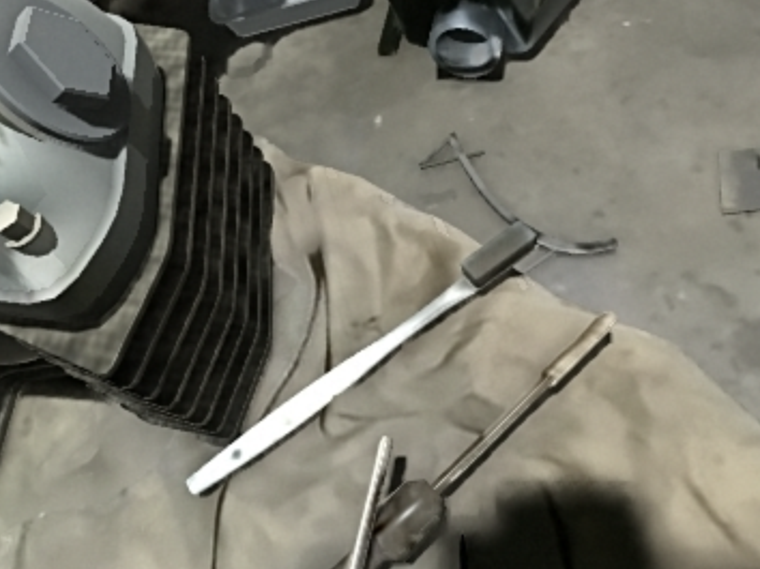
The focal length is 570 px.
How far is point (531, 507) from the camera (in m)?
0.190
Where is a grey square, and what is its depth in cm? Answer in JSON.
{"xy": [741, 181], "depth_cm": 57.9}
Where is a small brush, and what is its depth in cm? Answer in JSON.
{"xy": [497, 263], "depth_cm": 21.2}
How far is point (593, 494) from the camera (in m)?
0.190
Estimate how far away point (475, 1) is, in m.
0.613
